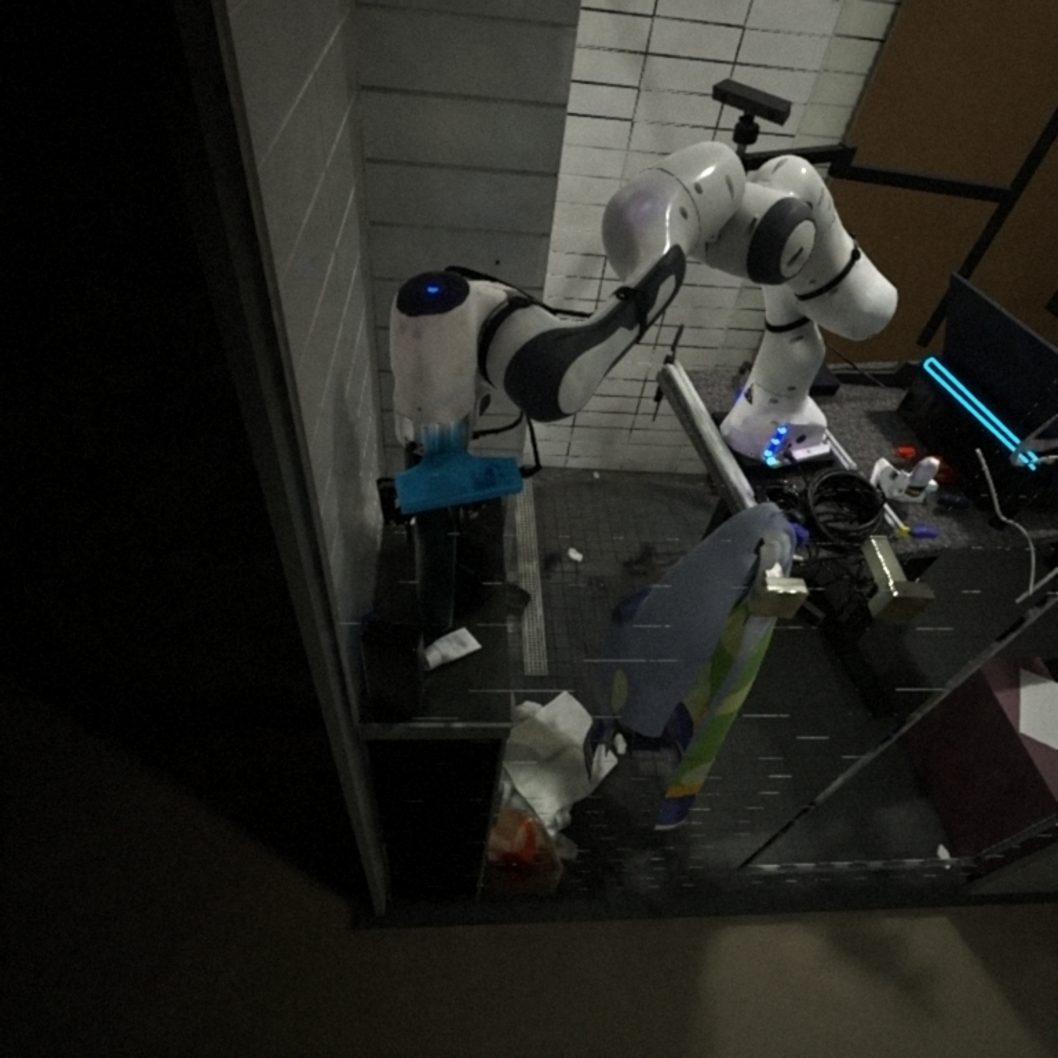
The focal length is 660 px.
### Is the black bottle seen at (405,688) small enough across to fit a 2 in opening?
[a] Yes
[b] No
[b] No

